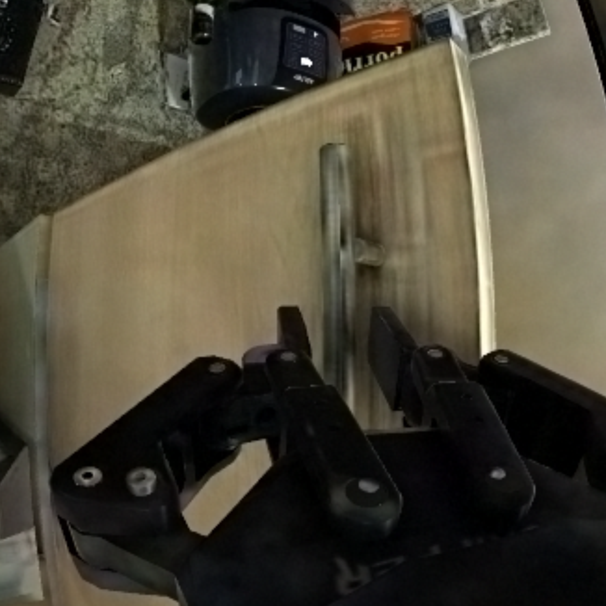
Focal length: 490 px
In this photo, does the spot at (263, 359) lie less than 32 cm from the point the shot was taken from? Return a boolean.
True
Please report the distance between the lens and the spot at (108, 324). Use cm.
About 34.1 cm.
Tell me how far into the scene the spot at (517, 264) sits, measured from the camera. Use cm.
About 90.8 cm.
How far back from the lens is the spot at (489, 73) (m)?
About 0.943 m.
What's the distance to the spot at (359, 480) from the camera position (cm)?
About 7.6 cm.
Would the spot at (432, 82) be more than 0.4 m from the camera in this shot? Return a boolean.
False
